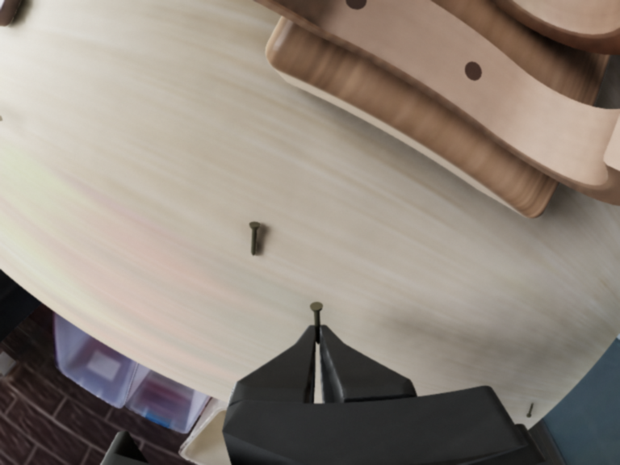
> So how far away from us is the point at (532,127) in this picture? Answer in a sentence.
Along the camera's viewing axis, the point at (532,127) is 69 millimetres out.
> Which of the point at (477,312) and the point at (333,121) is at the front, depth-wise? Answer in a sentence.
Of the point at (477,312) and the point at (333,121), the shallower in depth is the point at (333,121).
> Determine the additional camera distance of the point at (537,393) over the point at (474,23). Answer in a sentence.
The depth offset of the point at (537,393) relative to the point at (474,23) is 150 millimetres.
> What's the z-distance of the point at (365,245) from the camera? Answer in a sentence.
From the viewpoint of this photo, the point at (365,245) is 160 millimetres away.
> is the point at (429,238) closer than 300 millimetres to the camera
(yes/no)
Yes
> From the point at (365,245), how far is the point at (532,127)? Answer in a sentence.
The Euclidean distance from the point at (365,245) to the point at (532,127) measures 105 millimetres.
